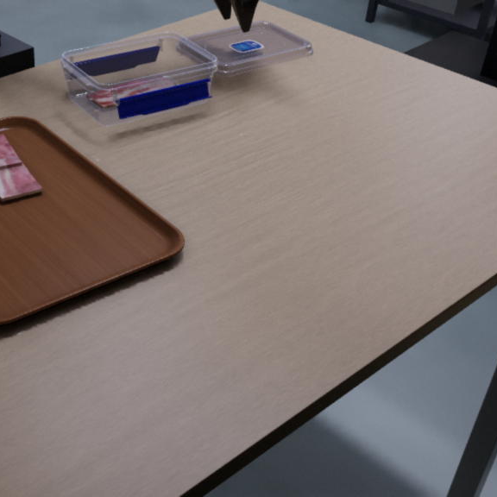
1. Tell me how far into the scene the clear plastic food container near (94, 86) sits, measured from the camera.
roughly 115.2 cm
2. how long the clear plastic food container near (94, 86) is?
roughly 22.3 cm
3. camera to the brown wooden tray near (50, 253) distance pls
roughly 93.4 cm
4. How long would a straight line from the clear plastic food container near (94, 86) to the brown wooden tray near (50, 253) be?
roughly 31.7 cm
